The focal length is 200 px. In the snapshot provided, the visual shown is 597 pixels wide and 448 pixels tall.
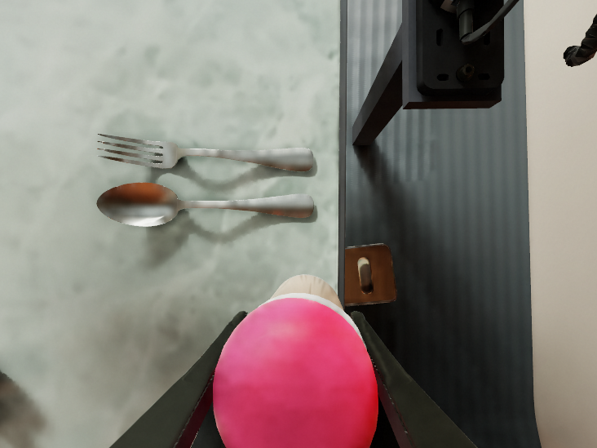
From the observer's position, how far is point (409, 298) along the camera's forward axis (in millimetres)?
495

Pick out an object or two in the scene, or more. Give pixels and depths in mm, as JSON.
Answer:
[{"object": "silver spoon", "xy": [126, 204], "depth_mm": 187}, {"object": "silver fork", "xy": [294, 156], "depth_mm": 188}]

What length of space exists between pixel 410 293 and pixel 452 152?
36.8 cm

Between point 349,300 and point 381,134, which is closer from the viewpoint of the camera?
point 349,300

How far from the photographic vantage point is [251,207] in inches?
7.32

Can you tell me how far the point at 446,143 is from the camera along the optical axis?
493 millimetres

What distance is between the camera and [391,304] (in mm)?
496

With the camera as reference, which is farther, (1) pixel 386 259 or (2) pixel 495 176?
(2) pixel 495 176

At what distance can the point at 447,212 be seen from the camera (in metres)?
0.493

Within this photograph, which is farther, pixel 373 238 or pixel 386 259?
pixel 373 238

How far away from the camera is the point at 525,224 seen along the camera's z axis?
0.488 meters

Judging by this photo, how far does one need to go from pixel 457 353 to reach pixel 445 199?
15.20 inches

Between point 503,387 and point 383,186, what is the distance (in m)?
0.582

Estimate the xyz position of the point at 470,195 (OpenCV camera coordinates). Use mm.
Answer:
(430, -72, 491)

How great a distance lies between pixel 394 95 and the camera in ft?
0.989

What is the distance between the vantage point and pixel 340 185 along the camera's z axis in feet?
0.628

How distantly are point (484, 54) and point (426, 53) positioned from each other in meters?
0.049

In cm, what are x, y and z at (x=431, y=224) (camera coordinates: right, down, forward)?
(33.5, 0.2, 49.4)
